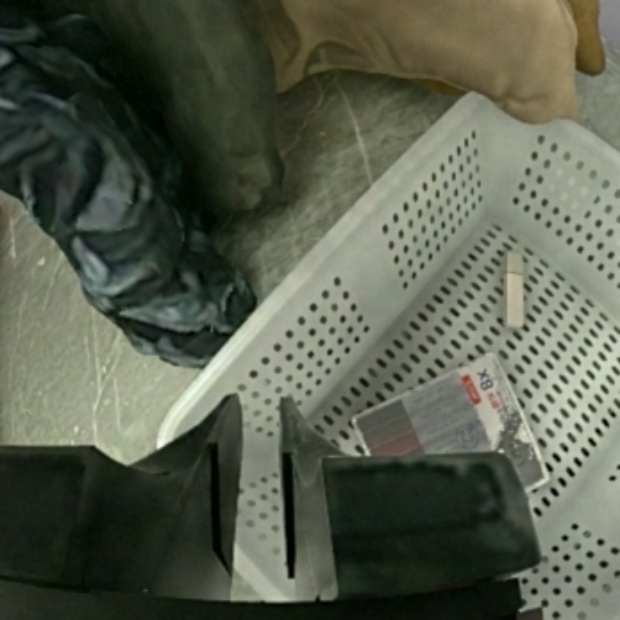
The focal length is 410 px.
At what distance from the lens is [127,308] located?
0.736 ft

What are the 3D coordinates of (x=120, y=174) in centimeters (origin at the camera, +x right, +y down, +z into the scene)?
(-8.8, -7.0, 17.8)

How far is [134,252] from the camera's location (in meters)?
0.205

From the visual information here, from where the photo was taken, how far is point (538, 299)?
0.974 feet

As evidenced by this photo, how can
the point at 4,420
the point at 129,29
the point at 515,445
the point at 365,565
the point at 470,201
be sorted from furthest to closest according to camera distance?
1. the point at 4,420
2. the point at 470,201
3. the point at 515,445
4. the point at 129,29
5. the point at 365,565

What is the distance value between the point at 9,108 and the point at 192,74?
102 millimetres

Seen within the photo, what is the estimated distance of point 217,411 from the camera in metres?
0.116

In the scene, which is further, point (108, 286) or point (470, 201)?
point (470, 201)

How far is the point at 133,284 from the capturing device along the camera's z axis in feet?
0.708

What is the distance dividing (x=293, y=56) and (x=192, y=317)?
0.238m

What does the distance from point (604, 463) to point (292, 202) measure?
0.331 meters

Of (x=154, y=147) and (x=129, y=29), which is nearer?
(x=129, y=29)

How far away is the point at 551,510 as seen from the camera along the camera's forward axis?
0.780ft

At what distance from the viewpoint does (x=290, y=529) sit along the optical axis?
3.31 inches

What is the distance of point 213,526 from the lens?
8.4 cm

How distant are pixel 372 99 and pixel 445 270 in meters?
0.209

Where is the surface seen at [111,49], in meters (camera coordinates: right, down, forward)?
(-0.125, -0.190, 0.225)
